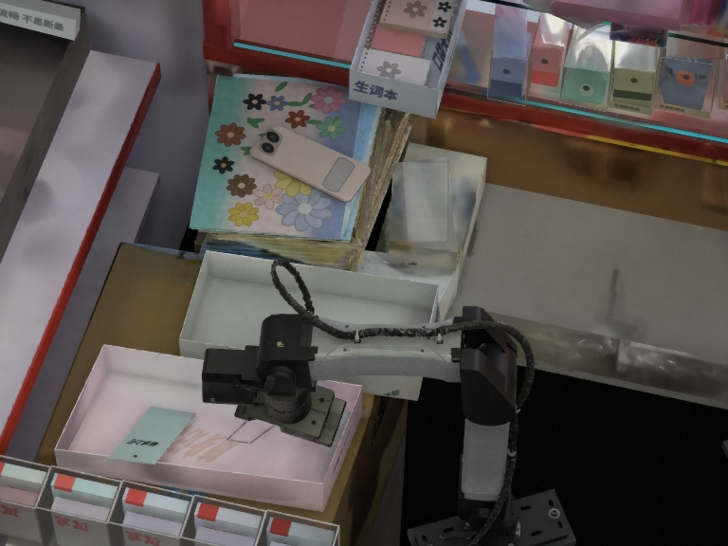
- Depth of the price card at <166, 429> from the viewer in m?
- About 2.96 meters.
- Give an estimate of the distance between the surface at <22, 430> and the picture book at <326, 122>. [m]
- About 0.64 meters.
- What's the depth to the beige phone at <286, 143> in m?
- About 3.17 meters.
- How far away from the viewer does the picture book at <326, 122> sit in m?
- About 3.20 meters.
